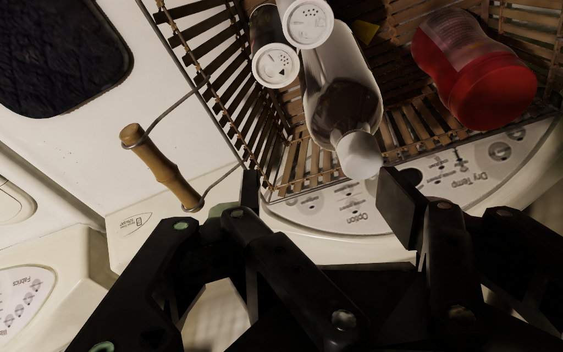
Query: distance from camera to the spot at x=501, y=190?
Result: about 38.0 cm
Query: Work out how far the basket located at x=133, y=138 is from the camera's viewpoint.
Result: about 27.9 cm
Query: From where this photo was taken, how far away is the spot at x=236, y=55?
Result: about 39.0 cm
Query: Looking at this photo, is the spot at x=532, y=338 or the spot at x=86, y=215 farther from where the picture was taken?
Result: the spot at x=86, y=215
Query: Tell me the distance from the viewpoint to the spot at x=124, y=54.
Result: about 37.3 cm
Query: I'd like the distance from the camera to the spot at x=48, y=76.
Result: about 36.9 cm
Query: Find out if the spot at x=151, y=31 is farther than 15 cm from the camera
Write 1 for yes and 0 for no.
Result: 1
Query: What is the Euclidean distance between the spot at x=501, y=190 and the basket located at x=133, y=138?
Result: about 36.9 cm
